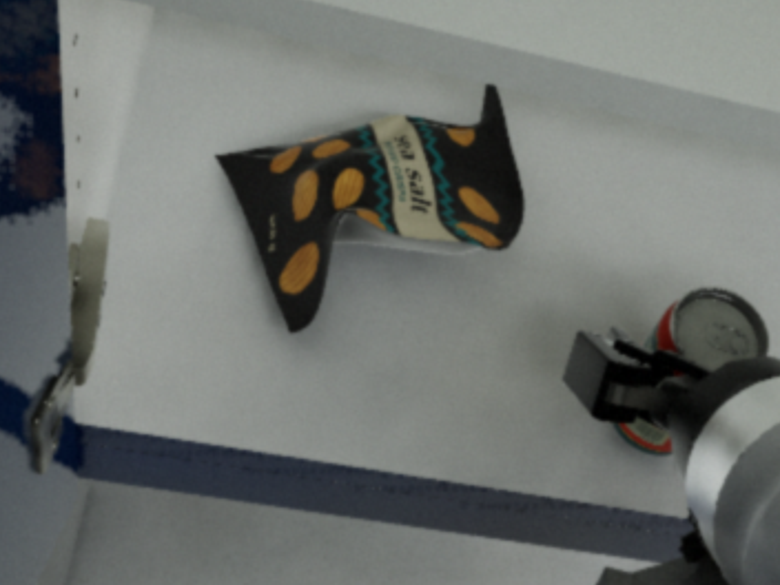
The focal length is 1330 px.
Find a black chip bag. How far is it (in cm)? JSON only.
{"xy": [375, 202], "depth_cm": 70.7}
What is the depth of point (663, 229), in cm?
82.4
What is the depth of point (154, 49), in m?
0.771
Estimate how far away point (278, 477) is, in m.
0.712
